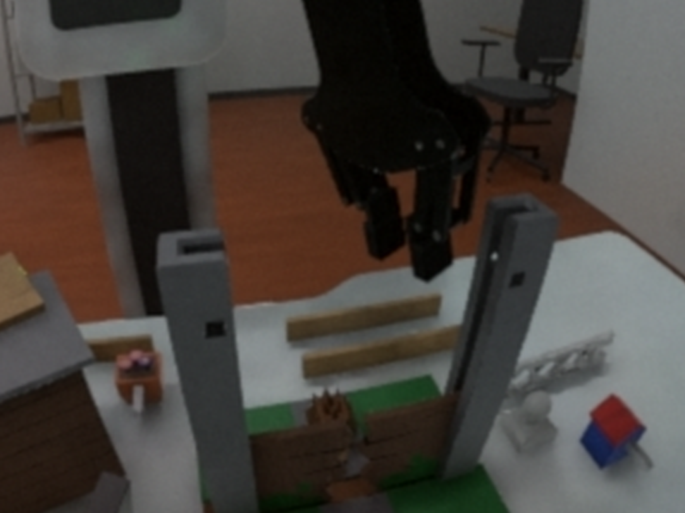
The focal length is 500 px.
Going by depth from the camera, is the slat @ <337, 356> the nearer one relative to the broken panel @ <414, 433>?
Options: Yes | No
No
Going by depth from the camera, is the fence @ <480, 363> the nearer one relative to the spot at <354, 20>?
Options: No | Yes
No
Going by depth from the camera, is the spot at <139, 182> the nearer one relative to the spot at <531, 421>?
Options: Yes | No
No
